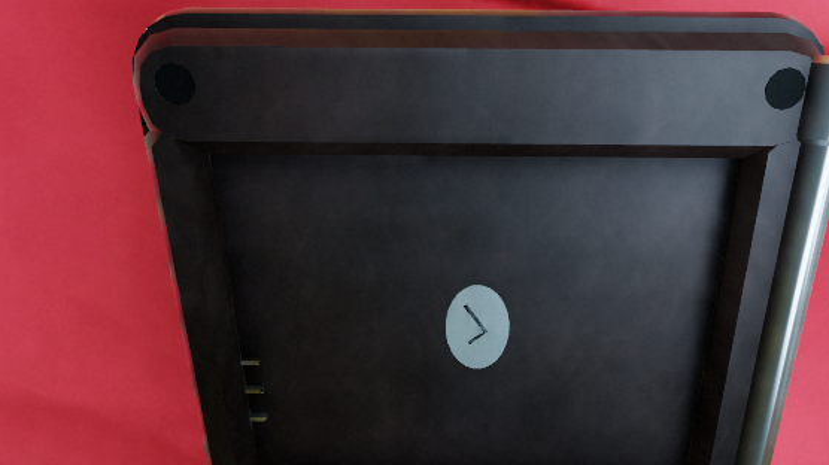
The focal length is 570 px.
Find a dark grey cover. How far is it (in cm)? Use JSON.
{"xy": [406, 304], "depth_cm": 6.4}
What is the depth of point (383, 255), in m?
0.062
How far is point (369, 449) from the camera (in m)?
0.071
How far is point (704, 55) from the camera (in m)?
0.051
